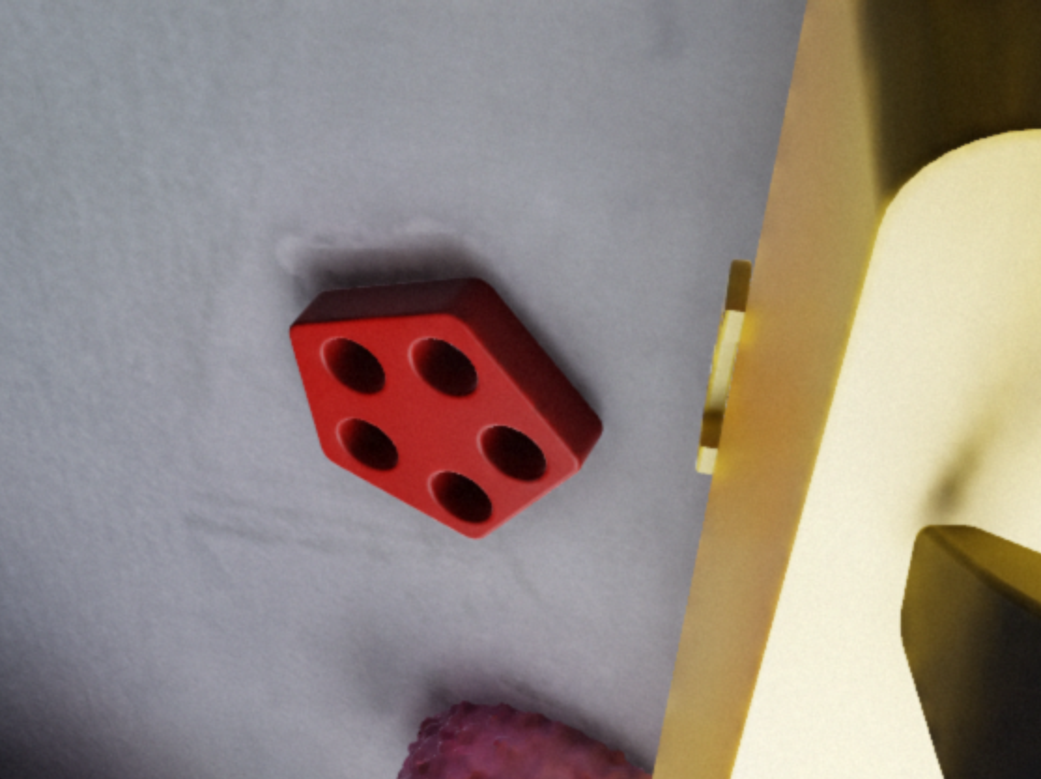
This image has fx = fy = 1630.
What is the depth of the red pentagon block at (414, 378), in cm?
27.8
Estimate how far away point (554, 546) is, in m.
0.299
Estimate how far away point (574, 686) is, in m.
0.328
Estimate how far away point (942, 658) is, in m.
0.117
